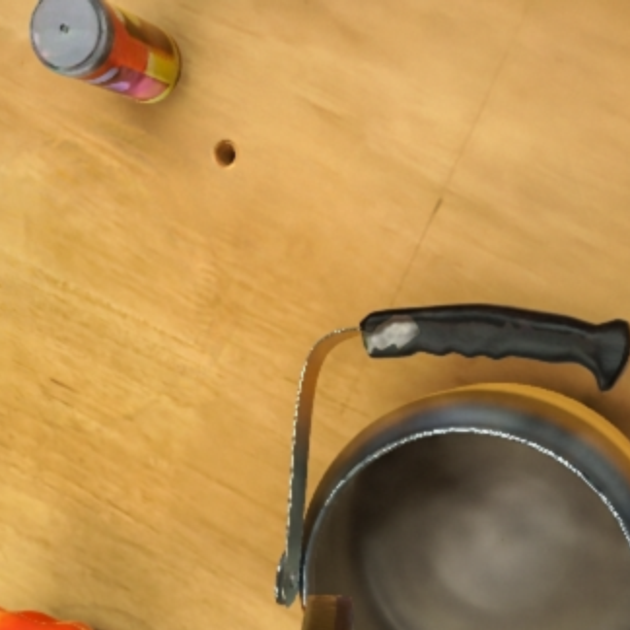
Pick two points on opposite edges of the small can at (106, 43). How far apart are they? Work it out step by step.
Actual size ≈ 2.6 cm
Edge pixels: (92, 85), (119, 6)
Size in the image = sqrt((119 - 92)^2 + (85 - 6)^2) = 83 px
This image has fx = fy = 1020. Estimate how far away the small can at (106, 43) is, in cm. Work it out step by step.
Depth = focal length * actual size / size in the image = 1020 * 2.6 / 83 = 32.0 cm
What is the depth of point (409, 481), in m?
0.362
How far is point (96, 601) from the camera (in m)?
0.408
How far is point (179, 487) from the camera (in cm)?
39.1
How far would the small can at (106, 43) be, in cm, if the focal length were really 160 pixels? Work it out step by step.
Depth = focal length * actual size / size in the image = 160 * 2.6 / 83 = 5.0 cm
